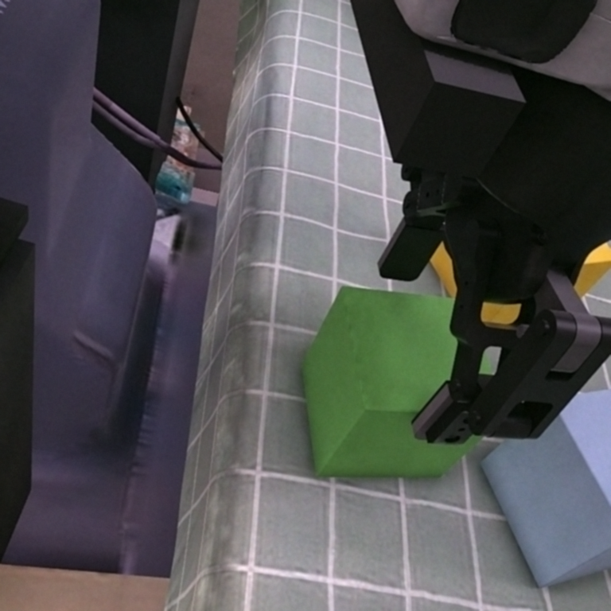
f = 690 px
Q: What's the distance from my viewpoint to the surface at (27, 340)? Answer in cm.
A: 44 centimeters
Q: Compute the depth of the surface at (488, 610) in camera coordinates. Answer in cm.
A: 33 centimeters
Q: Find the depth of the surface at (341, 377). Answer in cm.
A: 33 centimeters
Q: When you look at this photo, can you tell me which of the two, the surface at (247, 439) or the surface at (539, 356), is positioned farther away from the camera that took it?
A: the surface at (247, 439)
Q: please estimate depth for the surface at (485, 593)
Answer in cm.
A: 34 centimeters
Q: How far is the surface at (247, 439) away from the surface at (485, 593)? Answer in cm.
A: 14 centimeters
